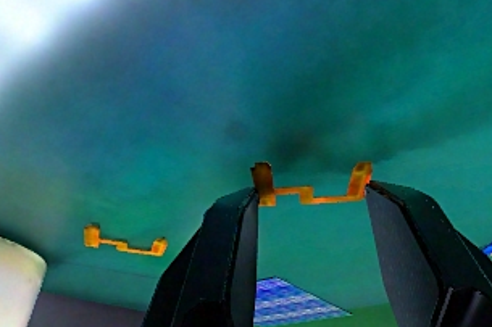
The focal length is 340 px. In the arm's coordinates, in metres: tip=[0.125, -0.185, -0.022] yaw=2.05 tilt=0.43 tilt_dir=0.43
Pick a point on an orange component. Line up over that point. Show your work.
Orange component: at (92, 235)
Going straight down, the gripper lands at: (309, 159)
Gap right in the image ≈ -0.096 m
Gap up in the image ≈ -0.048 m
Image right, in the arm's axes = (cos(yaw), sin(yaw)) = (cos(2.05), sin(2.05)) = (-0.461, 0.887)
Image up, in the arm's axes = (-sin(yaw), cos(yaw)) = (-0.887, -0.461)
Move = gap right × image right + gap up × image up = -0.096 × (-0.461, 0.887) + (-0.048) × (-0.887, -0.461) = (0.087, -0.063) m
Target = tip + move = (0.125, -0.185) + (0.087, -0.063) = (0.212, -0.248) m
Distance to move = √(0.087² + (-0.063)²) = 0.107 m
Lined up before moving (within 0.02 m)? 0.107 ≥ 0.02, so no
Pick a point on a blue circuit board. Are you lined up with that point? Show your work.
Blue circuit board: at (284, 300)
Going straight down, the gripper lands at: (309, 159)
Gap right in the image ≈ -0.016 m
Gap up in the image ≈ -0.173 m
Image right, in the arm's axes = (cos(yaw), sin(yaw)) = (cos(2.05), sin(2.05)) = (-0.461, 0.887)
Image up, in the arm's axes = (-sin(yaw), cos(yaw)) = (-0.887, -0.461)
Move = gap right × image right + gap up × image up = -0.016 × (-0.461, 0.887) + (-0.173) × (-0.887, -0.461) = (0.161, 0.066) m
Target = tip + move = (0.125, -0.185) + (0.161, 0.066) = (0.286, -0.119) m
Distance to move = √(0.161² + 0.066²) = 0.174 m
Lined up (within 0.02 m)? 0.174 ≥ 0.02, so no
